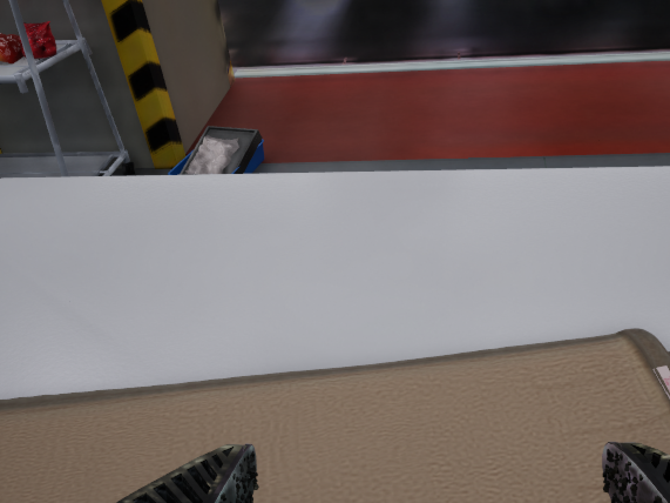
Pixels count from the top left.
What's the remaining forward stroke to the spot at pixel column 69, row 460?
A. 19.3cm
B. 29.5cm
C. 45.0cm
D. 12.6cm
D. 12.6cm
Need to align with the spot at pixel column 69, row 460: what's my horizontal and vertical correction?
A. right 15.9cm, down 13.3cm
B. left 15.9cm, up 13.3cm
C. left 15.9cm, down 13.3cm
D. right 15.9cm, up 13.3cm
C. left 15.9cm, down 13.3cm
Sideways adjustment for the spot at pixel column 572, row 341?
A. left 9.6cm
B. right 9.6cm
B. right 9.6cm
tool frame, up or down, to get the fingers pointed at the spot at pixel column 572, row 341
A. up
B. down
B. down
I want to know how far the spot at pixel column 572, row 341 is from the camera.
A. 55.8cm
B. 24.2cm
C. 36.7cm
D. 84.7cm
C. 36.7cm
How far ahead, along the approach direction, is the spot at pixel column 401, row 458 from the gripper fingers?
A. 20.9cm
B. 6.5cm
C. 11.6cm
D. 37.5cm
C. 11.6cm
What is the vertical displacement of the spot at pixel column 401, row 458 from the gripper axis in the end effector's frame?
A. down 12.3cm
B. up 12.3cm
A. down 12.3cm
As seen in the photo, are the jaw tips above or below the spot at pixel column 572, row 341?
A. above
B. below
B. below
